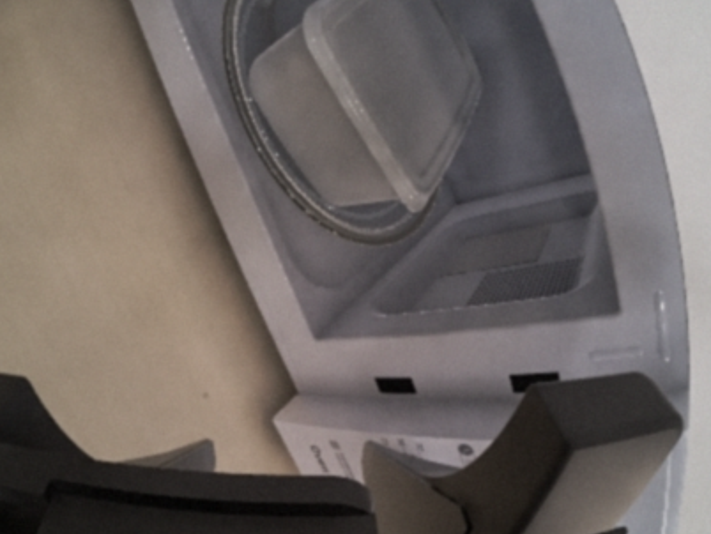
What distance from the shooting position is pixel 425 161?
281 millimetres

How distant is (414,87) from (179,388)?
0.236m

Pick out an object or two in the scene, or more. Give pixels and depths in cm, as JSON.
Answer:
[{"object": "white plastic container lid", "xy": [377, 48], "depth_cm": 25.6}]

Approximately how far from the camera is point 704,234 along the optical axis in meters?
0.379

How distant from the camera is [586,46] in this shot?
14.0 centimetres

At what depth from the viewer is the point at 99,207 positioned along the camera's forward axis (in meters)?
0.234

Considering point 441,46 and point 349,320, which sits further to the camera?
point 441,46

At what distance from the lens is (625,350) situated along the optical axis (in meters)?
0.179

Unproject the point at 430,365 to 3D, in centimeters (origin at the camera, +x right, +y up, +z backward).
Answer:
(4.0, -5.1, -24.0)

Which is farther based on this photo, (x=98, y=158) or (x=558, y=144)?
(x=558, y=144)

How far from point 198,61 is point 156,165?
7.1 centimetres

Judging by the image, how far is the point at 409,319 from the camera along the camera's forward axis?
0.848ft

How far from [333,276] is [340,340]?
56mm

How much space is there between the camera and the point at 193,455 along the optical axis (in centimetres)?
11.9

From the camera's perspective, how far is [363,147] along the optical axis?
0.823 feet

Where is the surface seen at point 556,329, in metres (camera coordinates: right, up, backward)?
(0.089, -0.028, -0.194)

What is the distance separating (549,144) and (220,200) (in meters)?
0.301

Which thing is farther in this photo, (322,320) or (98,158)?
(322,320)
